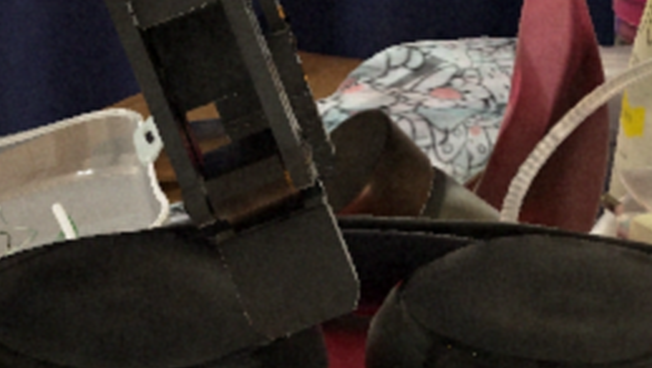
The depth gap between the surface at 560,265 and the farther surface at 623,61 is 23.9 cm.
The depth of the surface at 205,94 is 23.4 cm.
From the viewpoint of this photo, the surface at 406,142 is 41.9 cm away.
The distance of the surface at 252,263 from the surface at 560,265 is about 8.0 cm.
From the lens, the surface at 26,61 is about 108.3 cm away.
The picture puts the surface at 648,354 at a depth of 25.9 cm.
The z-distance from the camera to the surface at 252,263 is 24.0 cm.
